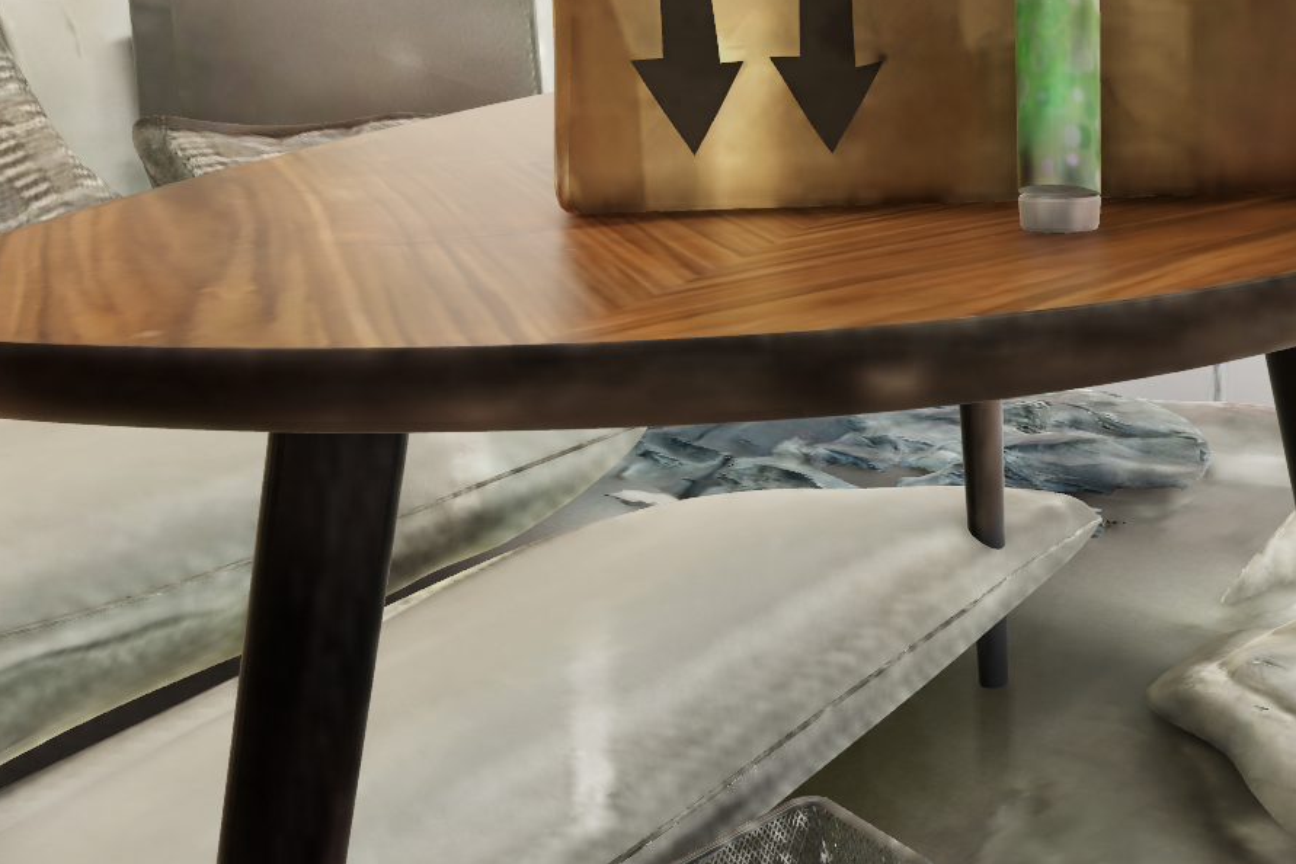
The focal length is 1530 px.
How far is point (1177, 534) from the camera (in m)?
1.304
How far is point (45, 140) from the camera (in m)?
1.412
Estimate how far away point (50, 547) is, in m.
0.757
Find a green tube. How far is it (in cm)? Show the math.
Location: (1066, 88)
Edge pixels: (1057, 3), (1059, 233)
Apparent size = sqrt((1059 - 1057)^2 + (233 - 3)^2) = 230 px
Real size: about 5.0 cm
Distance = focal length * real size / apparent size = 1530 * 5.0 / 230 = 33.3 cm
